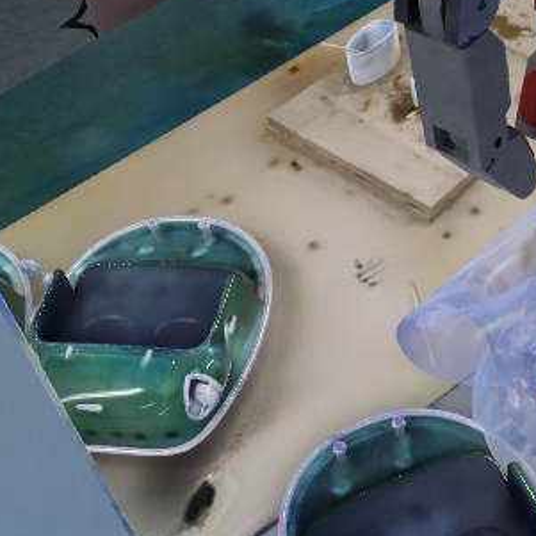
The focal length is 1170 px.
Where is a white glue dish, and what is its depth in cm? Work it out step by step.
Location: (373, 36)
Edge pixels: (368, 23), (377, 78)
Size in the image = √((377 - 368)² + (78 - 23)²) = 56 px
Actual size ≈ 4.0 cm
Distance = focal length · actual size / size in the image = 1170 · 4.0 / 56 = 83.6 cm
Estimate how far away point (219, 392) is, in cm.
64.1
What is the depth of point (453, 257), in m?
0.74
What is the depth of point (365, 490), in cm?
61.8
